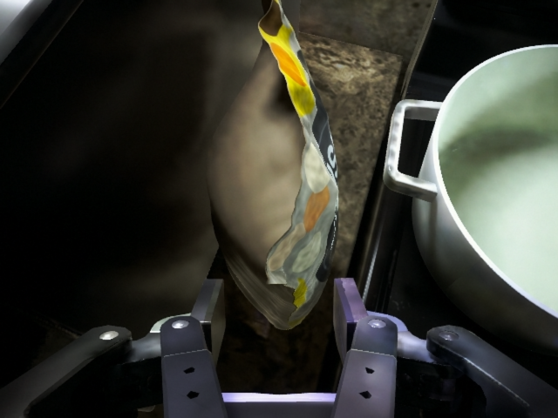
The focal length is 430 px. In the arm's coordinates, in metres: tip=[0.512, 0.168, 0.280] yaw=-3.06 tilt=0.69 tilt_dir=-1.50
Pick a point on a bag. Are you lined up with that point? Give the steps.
Bag: pixel (285, 269)
Going straight down, the gripper lands at: (276, 371)
Gap right in the image ≈ 0.003 m
Gap up in the image ≈ 0.019 m
Image right, in the arm's axes = (cos(yaw), sin(yaw)) = (cos(-3.06), sin(-3.06)) = (-0.997, -0.082)
Image up, in the arm's axes = (-sin(yaw), cos(yaw)) = (0.082, -0.997)
Move = gap right * image right + gap up * image up = 0.003 * (-0.997, -0.082) + 0.019 * (0.082, -0.997) = (-0.001, -0.019) m
Goal = tip + move = (0.512, 0.168) + (-0.001, -0.019) = (0.511, 0.149) m
Distance to move = sqrt((-0.001)^2 + (-0.019)^2) = 0.019 m
Lined up (within 0.02 m)? 0.019 < 0.02, so yes
